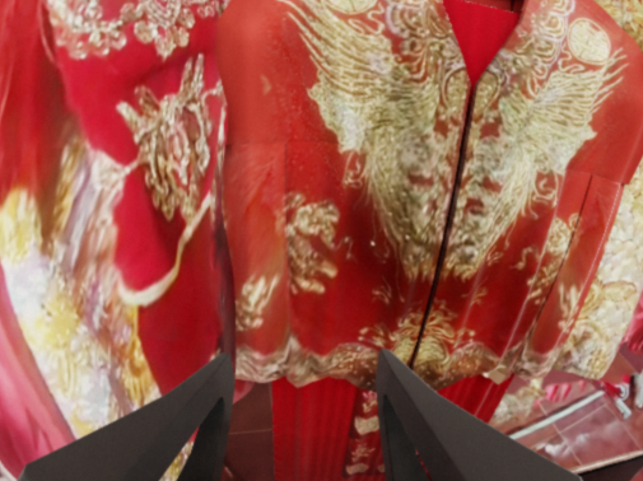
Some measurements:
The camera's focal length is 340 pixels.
The lateral correction needed for the red embroidered garment at (66, 23) is to the left.
Centering the claw on the multicolour embroidered garment at (87, 362) means moving it 18 cm left and 8 cm down.
The off-center distance of point (12, 201) from the gripper centerline is 17 cm left.
The side-to-side move that centers the gripper on point (338, 195) is 2 cm right.
